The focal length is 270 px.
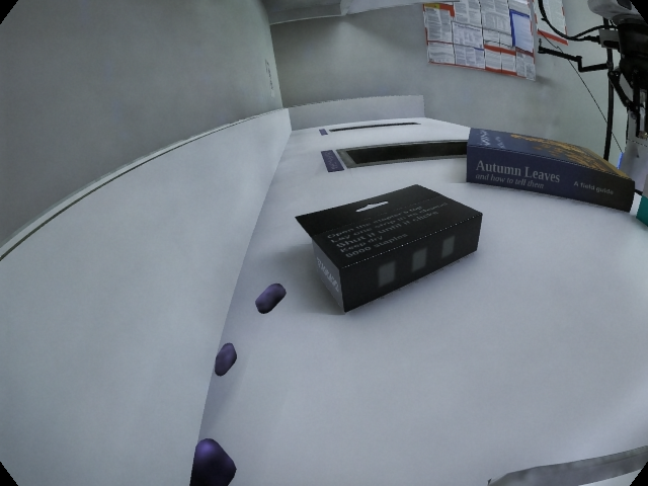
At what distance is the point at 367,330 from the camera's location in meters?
0.132

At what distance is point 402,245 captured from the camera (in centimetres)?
13.8

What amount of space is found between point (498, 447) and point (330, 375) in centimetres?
8.0

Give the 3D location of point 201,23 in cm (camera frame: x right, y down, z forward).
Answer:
(-12.1, -21.8, 18.5)

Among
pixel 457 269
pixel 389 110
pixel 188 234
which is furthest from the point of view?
pixel 389 110

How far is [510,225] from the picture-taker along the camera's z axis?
197 mm

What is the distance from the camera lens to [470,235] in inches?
6.31

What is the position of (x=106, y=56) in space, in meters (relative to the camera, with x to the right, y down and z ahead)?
(-0.102, -0.087, 0.074)

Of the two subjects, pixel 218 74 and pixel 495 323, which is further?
pixel 218 74

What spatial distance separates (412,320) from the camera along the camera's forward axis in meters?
0.132

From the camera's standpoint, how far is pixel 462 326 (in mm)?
121

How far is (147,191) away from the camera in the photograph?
3.51 inches

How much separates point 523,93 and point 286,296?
5.182ft

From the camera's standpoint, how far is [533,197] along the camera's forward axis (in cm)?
23.8

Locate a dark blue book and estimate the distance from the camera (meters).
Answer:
(568, 181), 0.215 meters

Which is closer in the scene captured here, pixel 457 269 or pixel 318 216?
pixel 457 269

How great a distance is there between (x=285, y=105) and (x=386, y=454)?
1147 mm

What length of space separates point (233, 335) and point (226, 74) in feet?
0.970
